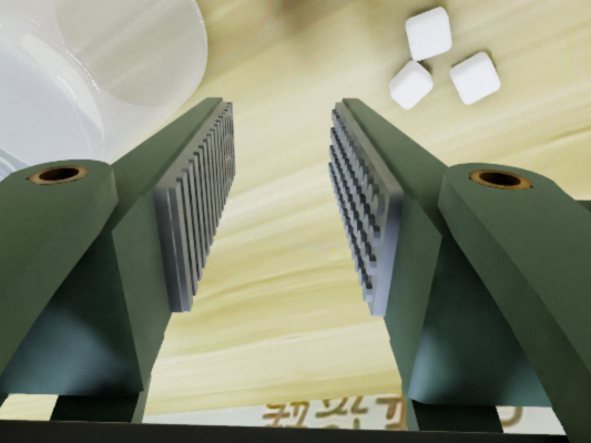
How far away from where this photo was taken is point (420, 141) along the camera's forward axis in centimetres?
21.5

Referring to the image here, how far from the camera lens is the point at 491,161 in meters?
0.218

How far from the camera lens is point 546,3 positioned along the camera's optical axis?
6.67 inches

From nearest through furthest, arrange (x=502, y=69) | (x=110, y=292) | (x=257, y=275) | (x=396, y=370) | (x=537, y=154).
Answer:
1. (x=110, y=292)
2. (x=502, y=69)
3. (x=537, y=154)
4. (x=257, y=275)
5. (x=396, y=370)

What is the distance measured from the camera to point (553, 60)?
0.600ft

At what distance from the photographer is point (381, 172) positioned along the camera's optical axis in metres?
0.062

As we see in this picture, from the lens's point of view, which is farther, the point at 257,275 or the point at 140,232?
the point at 257,275

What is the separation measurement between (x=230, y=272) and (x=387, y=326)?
25.3 centimetres

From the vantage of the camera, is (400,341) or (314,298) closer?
(400,341)

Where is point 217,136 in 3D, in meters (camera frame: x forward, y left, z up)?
(0.089, 0.018, 0.019)

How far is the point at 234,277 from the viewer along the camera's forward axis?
12.14 inches

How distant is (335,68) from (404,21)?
0.117 feet

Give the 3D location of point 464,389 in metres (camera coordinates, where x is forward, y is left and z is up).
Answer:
(0.050, -0.021, -0.021)

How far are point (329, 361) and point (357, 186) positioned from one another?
32.4 centimetres

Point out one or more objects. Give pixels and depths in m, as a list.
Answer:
- sugar cube (472,80): 0.179 m

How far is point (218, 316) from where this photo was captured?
1.133 ft

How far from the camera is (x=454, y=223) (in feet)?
0.133
